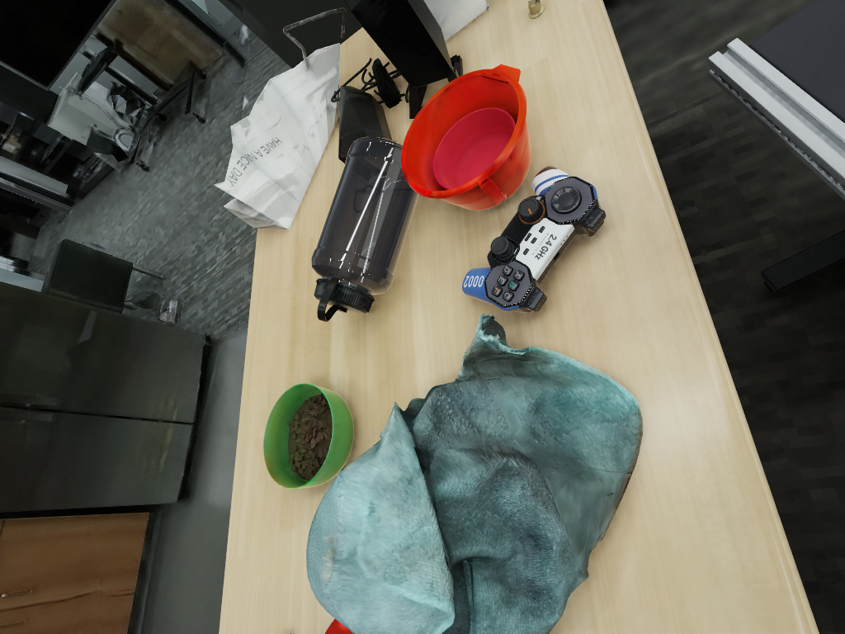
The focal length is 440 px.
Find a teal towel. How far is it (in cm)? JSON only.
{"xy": [514, 418], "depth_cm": 37.5}
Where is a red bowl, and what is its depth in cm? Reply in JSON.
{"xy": [512, 97], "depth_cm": 45.6}
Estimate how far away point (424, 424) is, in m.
0.371
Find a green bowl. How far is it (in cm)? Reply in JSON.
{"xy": [276, 417], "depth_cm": 55.8}
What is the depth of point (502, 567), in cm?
33.5
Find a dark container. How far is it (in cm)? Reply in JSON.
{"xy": [378, 189], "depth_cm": 49.7}
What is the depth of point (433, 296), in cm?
51.4
